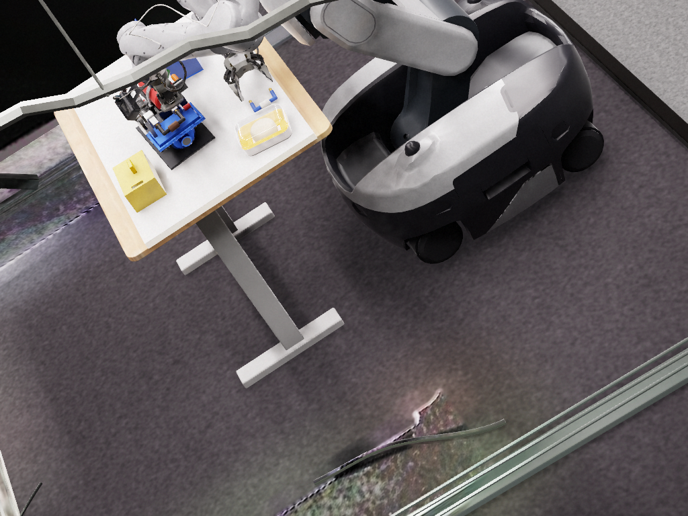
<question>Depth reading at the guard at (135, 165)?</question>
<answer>4.19 m</answer>
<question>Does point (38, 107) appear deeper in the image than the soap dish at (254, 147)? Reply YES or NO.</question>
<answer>NO</answer>
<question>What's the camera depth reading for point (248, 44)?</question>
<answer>3.70 m</answer>
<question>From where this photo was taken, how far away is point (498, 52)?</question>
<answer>4.68 m</answer>
